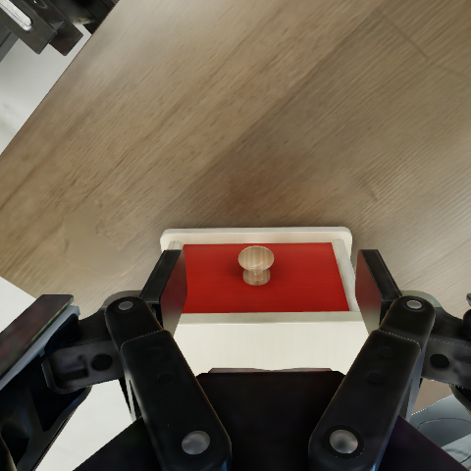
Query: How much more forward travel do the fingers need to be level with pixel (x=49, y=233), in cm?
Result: About 14.0 cm along the axis.
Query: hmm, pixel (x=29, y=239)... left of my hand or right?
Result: Pixel (x=29, y=239)? left.
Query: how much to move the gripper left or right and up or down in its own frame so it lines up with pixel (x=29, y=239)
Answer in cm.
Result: It's 19.1 cm left and 5.3 cm down.
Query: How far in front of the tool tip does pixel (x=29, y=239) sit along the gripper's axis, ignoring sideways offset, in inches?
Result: 5.5 in in the pointing direction.
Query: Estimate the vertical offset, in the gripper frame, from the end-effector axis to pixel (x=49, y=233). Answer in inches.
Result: Go 1.9 in down.
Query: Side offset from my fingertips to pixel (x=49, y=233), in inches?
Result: Roughly 6.8 in left.
